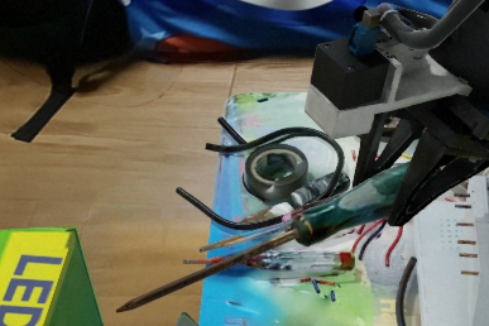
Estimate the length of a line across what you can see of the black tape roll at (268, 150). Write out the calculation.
True size ≈ 5.3 cm
Edges: (245, 171), (307, 171)
Apparent size = 307 - 245 = 62 px
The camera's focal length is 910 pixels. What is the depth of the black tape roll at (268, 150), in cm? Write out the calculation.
Distance from the camera = focal length × true size / apparent size = 910 × 5.3 / 62 = 77.8 cm
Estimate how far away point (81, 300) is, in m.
0.53
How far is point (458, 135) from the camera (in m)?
0.53
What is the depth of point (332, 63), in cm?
47.5
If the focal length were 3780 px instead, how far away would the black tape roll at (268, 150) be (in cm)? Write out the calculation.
Distance from the camera = focal length × true size / apparent size = 3780 × 5.3 / 62 = 323.1 cm
